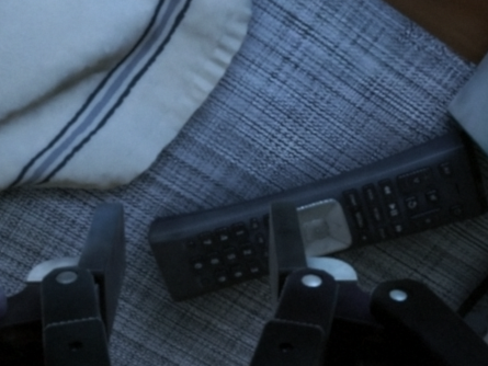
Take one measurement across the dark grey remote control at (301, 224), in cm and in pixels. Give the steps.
True span: about 18.7 cm
Edge pixels: (159, 268), (480, 169)
Span in the image = sqrt((480 - 159)^2 + (268 - 169)^2) = 336 px
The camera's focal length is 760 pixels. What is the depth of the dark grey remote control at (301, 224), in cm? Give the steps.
Depth = focal length * true span / span in the image = 760 * 18.7 / 336 = 42.3 cm
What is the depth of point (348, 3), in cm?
40.2
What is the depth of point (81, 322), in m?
0.149
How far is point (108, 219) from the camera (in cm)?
20.3
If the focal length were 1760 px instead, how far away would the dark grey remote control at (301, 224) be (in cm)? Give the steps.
Depth = focal length * true span / span in the image = 1760 * 18.7 / 336 = 98.0 cm
